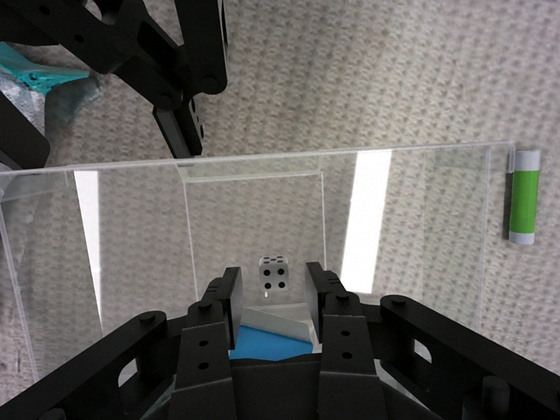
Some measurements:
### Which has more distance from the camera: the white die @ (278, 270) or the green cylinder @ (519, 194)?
I think the green cylinder.

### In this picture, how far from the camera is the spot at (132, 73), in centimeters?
Roughly 10.3 cm from the viewpoint.

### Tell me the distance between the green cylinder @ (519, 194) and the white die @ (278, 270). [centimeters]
Roughly 20.3 cm.

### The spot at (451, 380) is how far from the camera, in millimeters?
It's about 82 mm away.

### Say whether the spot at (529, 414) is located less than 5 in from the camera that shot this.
yes

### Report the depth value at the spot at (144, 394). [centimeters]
Depth: 9.6 cm.

